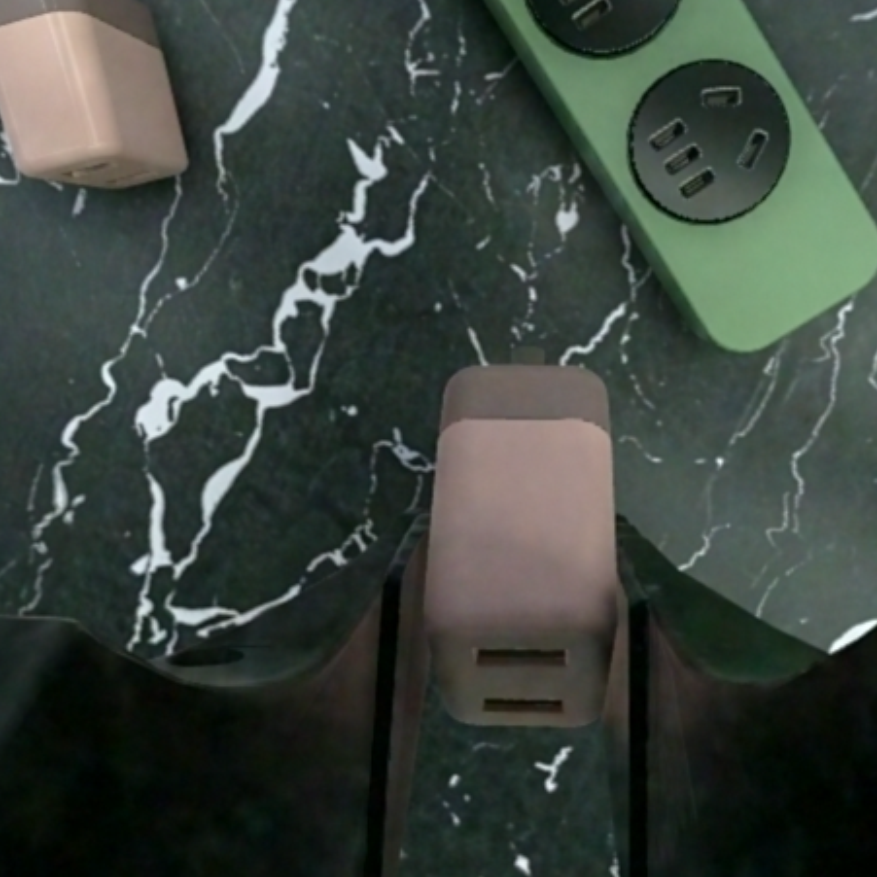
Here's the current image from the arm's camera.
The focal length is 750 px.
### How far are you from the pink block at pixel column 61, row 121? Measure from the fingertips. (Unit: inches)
5.4 inches

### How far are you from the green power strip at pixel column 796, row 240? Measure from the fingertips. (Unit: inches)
3.6 inches

